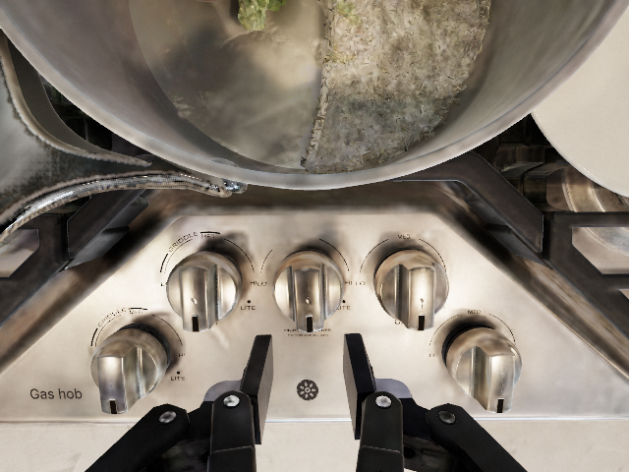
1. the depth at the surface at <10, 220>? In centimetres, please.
It's roughly 11.9cm from the lens.
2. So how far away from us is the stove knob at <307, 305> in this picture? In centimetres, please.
About 22.0cm from the camera.
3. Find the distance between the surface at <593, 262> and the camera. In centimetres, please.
29.2cm from the camera.
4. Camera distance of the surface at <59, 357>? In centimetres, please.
Somewhere near 26.8cm.
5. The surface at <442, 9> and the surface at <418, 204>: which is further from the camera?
The surface at <418, 204> is more distant.
